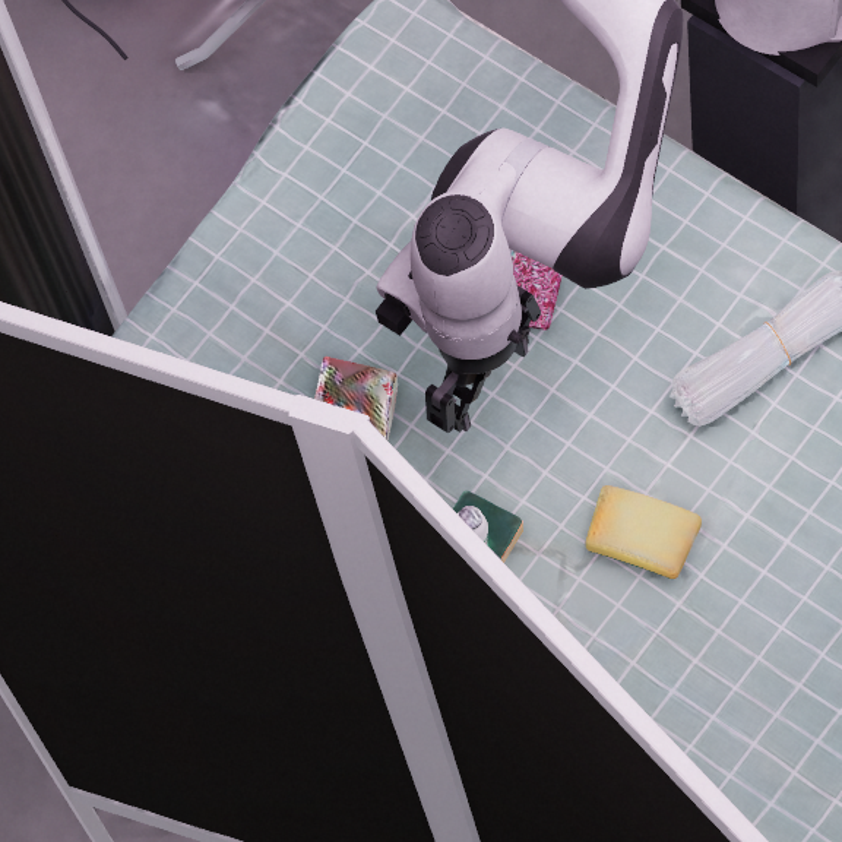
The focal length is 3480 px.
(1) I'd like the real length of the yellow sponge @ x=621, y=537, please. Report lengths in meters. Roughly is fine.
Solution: around 0.1 m
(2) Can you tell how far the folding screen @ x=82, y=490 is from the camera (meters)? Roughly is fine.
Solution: around 2.9 m
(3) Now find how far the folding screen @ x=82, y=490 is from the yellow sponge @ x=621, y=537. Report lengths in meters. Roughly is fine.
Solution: around 0.8 m
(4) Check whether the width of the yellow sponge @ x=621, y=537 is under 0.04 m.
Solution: no
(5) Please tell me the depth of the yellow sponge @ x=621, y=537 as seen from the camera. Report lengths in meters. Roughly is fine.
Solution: around 3.4 m
